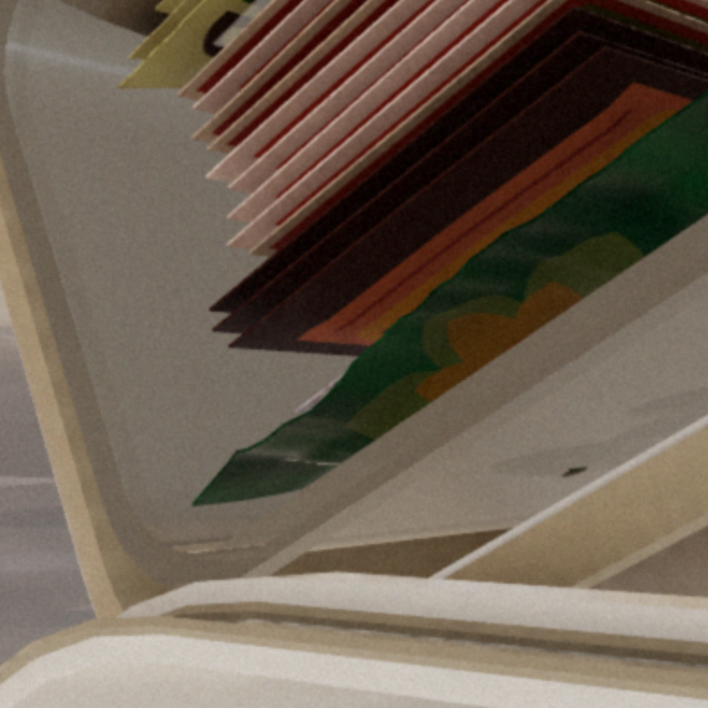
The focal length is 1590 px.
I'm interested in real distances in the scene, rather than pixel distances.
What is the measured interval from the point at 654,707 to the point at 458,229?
0.263 feet

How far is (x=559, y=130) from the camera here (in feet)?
0.467

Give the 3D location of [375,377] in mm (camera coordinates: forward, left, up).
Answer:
(148, -2, -2)

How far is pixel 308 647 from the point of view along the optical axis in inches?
3.71

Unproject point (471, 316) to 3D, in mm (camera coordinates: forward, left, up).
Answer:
(145, -11, 3)

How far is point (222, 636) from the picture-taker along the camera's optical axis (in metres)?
0.099

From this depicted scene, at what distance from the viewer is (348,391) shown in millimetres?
149

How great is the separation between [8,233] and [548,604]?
12.4 cm

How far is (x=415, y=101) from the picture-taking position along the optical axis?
0.514 ft

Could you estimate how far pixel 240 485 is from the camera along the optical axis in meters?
0.164

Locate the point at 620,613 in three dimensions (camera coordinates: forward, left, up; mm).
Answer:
(92, -15, -15)

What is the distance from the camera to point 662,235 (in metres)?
0.137

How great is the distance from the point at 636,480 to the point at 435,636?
0.043 m

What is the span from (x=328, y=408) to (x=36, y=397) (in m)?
0.059

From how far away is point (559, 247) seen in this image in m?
0.137

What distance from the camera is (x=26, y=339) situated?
198mm
